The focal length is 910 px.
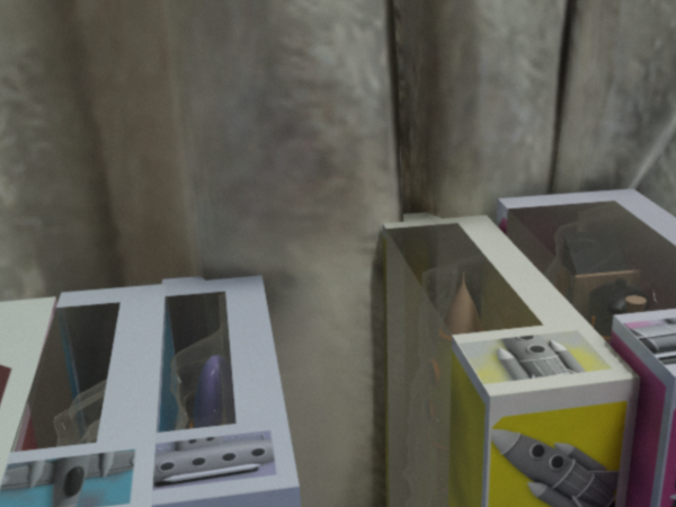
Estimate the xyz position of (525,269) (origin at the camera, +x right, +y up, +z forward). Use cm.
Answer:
(6.8, -0.6, 32.8)

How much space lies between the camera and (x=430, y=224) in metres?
0.38

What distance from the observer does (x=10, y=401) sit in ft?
0.96

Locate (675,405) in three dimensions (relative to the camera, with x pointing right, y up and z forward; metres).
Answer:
(0.090, -0.040, 0.236)

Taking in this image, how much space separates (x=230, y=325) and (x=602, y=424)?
0.14 m

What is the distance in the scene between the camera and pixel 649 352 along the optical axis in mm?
247

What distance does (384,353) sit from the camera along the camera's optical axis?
400mm

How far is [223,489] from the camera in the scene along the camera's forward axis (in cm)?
24.2

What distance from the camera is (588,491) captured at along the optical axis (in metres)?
0.26

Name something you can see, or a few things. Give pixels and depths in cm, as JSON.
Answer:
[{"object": "teal figure box", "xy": [67, 429], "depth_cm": 27.4}]

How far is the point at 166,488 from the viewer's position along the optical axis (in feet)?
0.80

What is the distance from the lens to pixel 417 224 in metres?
0.38
